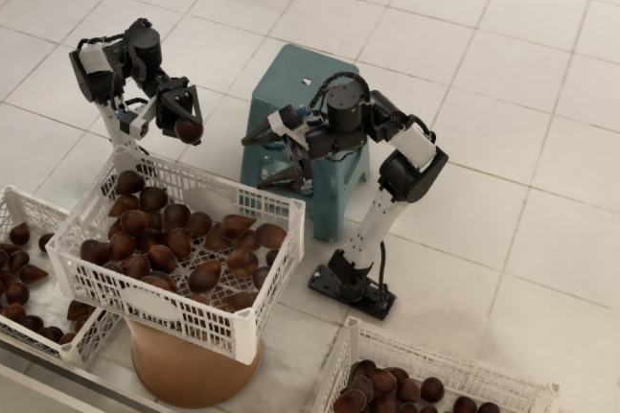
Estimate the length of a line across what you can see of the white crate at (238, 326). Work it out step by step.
True span ≈ 30.3 cm
Edges: (146, 324), (203, 172)
Apparent span = √((203 − 146)² + (324 − 172)²) = 162 px
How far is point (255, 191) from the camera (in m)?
1.416
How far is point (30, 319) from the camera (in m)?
1.676
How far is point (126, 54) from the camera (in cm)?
146.5
